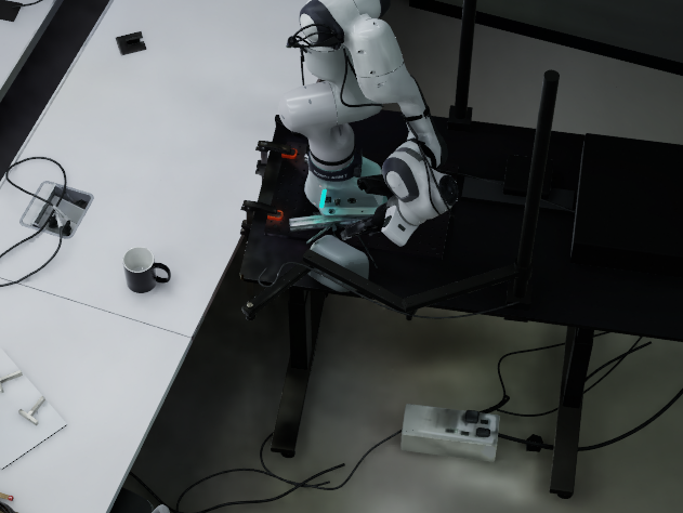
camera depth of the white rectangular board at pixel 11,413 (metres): 4.26
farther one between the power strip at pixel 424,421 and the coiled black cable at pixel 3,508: power strip
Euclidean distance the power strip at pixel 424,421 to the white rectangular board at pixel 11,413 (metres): 1.29
